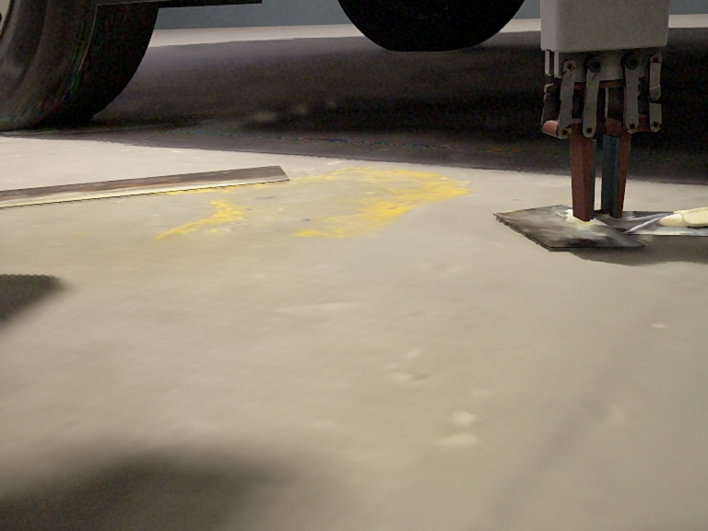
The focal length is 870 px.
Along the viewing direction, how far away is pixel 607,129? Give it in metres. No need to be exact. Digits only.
0.65
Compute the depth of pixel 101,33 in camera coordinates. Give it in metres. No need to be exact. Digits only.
1.31
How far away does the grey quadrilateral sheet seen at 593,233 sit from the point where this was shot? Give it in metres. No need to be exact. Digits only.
0.68
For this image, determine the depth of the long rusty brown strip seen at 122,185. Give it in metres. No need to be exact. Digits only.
0.96
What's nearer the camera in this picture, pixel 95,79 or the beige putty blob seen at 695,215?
beige putty blob seen at 695,215
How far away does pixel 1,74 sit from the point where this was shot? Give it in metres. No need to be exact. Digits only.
1.34
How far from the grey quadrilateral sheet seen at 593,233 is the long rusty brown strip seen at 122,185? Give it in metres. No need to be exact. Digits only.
0.53
